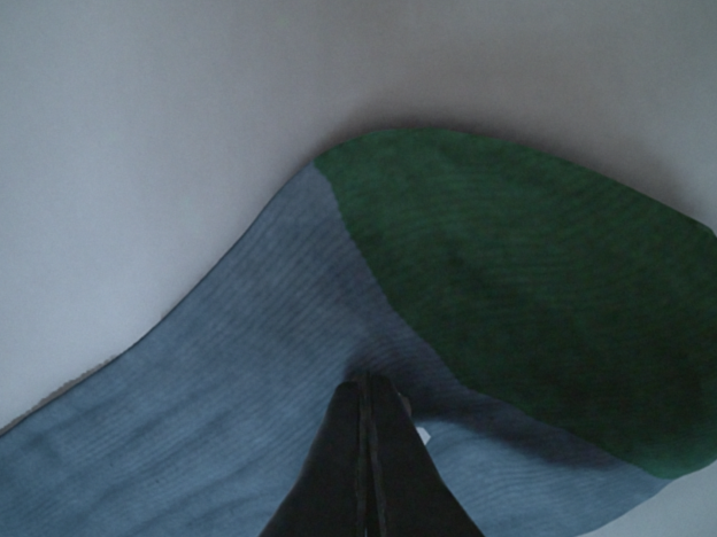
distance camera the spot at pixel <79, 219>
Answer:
Its depth is about 92 millimeters.
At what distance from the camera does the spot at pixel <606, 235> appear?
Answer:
The camera is 59 millimeters from the spot at pixel <606, 235>.
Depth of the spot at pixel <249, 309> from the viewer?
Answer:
Close to 91 millimeters.
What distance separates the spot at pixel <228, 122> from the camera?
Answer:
I'd say 82 millimeters.
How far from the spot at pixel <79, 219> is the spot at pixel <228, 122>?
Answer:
Close to 35 millimeters.
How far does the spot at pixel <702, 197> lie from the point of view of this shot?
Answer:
The spot at pixel <702, 197> sits about 78 millimeters away.
